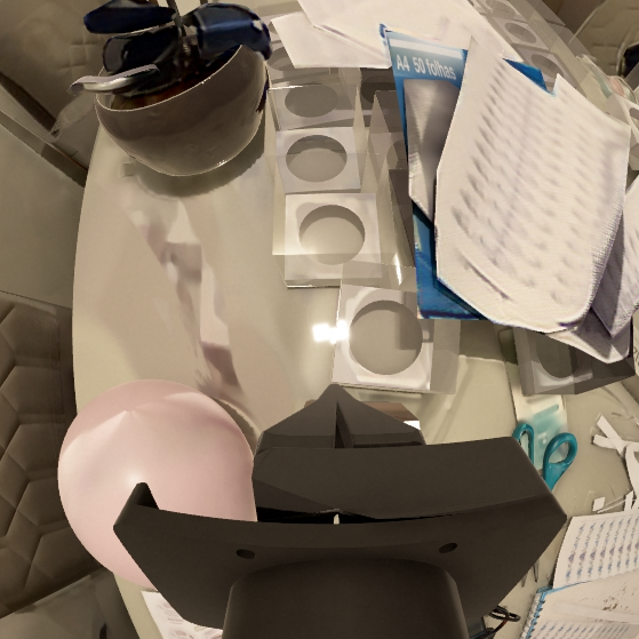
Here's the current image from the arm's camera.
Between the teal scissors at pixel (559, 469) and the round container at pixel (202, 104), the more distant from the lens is the teal scissors.
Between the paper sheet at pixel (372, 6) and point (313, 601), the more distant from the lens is the paper sheet at pixel (372, 6).
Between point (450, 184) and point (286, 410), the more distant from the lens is point (286, 410).
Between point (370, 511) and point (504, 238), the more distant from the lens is point (504, 238).
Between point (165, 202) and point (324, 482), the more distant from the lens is point (165, 202).
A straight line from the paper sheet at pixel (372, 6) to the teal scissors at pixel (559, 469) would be 60.5 cm long.
